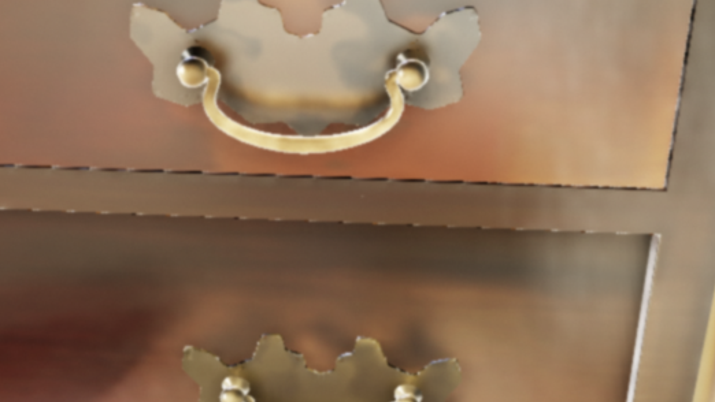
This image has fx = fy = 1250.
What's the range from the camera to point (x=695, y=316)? 405 millimeters
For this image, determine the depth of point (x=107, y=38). 361 millimeters
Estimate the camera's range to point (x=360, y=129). 359 millimeters
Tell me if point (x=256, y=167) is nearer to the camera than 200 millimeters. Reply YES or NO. NO
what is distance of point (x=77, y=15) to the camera 357 millimeters
